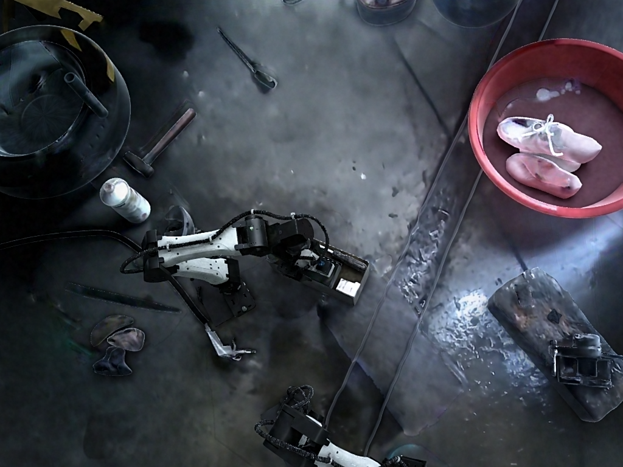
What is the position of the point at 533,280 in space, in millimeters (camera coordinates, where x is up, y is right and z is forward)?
(-125, 587, 1483)

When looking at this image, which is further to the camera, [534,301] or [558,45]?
[558,45]

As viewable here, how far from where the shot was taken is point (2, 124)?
6.059ft

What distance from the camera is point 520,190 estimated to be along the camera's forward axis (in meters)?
1.608

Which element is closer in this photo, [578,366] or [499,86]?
[578,366]

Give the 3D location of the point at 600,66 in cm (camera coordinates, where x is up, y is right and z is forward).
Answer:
(48.0, 83.1, 161.2)

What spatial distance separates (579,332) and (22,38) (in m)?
1.870

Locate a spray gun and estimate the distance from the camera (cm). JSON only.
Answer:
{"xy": [229, 353], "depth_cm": 159.8}

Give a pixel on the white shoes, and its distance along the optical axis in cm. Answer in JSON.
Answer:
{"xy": [581, 146], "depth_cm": 154.1}

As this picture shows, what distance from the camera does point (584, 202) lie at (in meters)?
1.579

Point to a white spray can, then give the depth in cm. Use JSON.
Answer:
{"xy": [121, 194], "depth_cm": 158.6}

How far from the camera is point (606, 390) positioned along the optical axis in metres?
1.398

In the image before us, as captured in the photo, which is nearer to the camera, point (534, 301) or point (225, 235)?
point (225, 235)

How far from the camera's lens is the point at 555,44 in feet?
5.237

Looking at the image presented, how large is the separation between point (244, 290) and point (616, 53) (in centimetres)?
124.5

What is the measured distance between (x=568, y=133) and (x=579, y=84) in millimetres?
230

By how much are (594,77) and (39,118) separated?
1.732 m

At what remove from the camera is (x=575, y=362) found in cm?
140.4

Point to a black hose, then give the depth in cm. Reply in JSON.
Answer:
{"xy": [121, 238], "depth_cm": 172.9}

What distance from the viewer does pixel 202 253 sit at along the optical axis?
126.0cm

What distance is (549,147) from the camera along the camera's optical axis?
1558 millimetres

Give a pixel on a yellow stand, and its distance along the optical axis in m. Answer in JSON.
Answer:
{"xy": [51, 8], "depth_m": 1.885}
